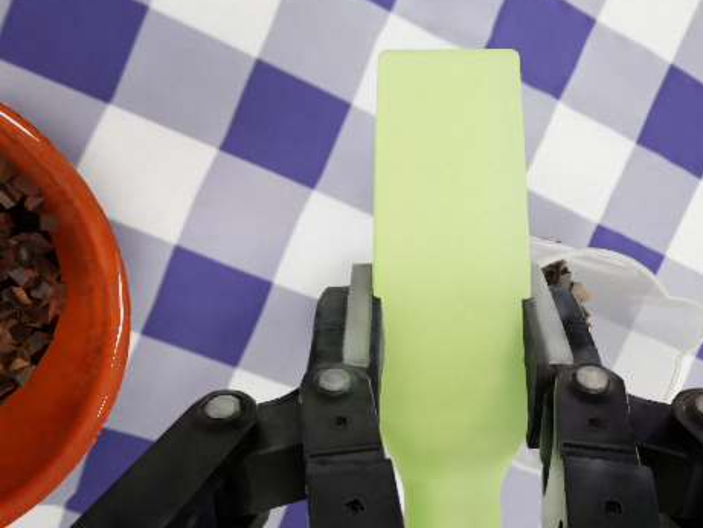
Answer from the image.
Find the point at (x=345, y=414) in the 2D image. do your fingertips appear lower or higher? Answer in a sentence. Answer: In the 2D image, the fingertips appear higher than the point at (x=345, y=414).
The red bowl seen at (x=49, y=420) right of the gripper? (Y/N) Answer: N.
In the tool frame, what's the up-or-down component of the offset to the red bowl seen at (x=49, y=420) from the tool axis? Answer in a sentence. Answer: Seen from the wrist camera, the red bowl seen at (x=49, y=420) sits off the gripper axis vertically, at 8.9 cm down.
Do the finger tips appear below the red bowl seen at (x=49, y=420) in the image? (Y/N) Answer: N.
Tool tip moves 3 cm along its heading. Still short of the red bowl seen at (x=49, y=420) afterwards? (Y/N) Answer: Y.
